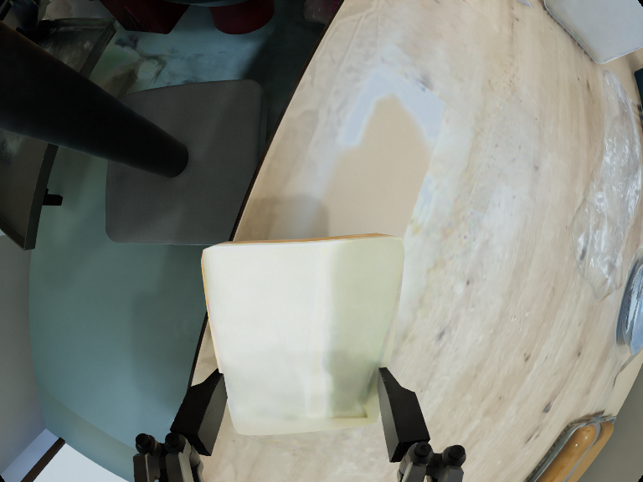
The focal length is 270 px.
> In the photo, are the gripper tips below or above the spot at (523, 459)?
above
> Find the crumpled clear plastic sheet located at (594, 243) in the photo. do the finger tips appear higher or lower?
lower
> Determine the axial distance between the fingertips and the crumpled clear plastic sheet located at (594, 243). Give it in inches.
4.4
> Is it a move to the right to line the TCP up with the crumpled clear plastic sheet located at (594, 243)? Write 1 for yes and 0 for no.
1
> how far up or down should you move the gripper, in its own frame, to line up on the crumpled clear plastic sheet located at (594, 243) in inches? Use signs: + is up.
1.0
